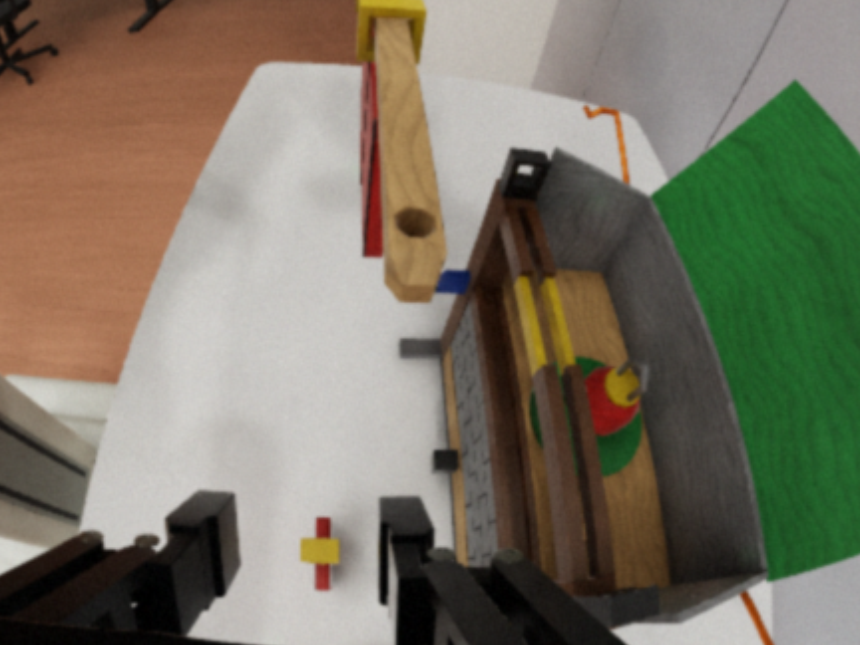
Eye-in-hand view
Please report the left/right offset of the lantern from the gripper.
right: 0.130 m

aim check on the spot at (311, 446), tolerance 0.03 m
Reply YES or NO.
NO

Is the spot at (665, 387) at a distance of less than 0.098 m from the tips of the gripper fingers? Reply YES or NO.
NO

Distance of the spot at (474, 548) from the gripper fingertips?
0.203 m

Looking through the gripper camera, what's the vertical distance between the gripper's aim line and the lantern?
up: 0.005 m

Along the approach vector, what's the offset from the TCP to the spot at (311, 446)?
0.249 m

How far forward, along the gripper's axis, is the lantern from the tips of the jaws?
0.112 m

